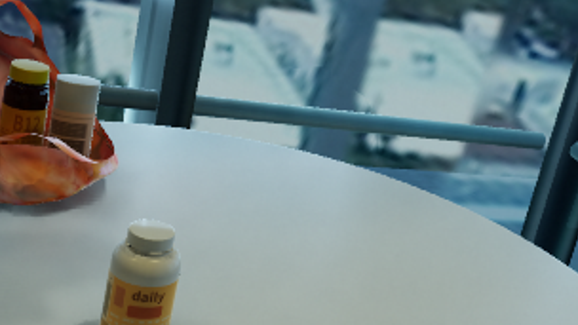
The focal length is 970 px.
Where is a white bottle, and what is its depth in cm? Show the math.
Pixel: (128, 314)
Edges: (106, 290), (174, 302)
Span in pixels = sqrt((174 - 106)^2 + (302 - 290)^2) = 69 px
True span: about 5.4 cm
Depth = focal length * true span / span in pixels = 970 * 5.4 / 69 = 75.9 cm
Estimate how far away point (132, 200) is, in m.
1.047
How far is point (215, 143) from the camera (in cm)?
127.3
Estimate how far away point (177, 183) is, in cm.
112.1
